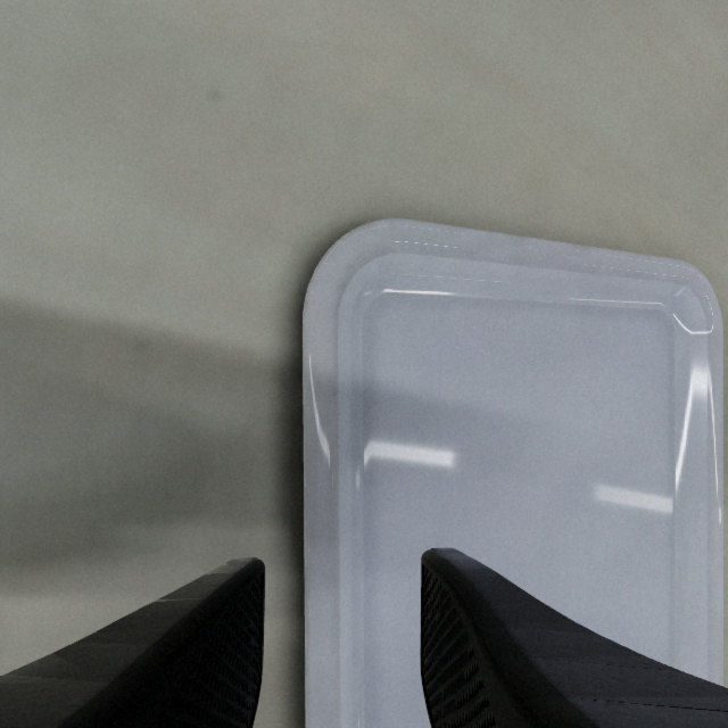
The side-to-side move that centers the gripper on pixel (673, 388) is 14.3 centimetres to the right.
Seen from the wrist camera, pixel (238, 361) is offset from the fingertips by 3.1 centimetres to the left.
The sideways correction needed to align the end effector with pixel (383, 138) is 1.0 centimetres to the right.
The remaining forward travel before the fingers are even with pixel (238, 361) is 3.9 centimetres.
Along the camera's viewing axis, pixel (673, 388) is 19.1 centimetres out.
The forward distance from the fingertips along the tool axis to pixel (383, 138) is 5.5 centimetres.
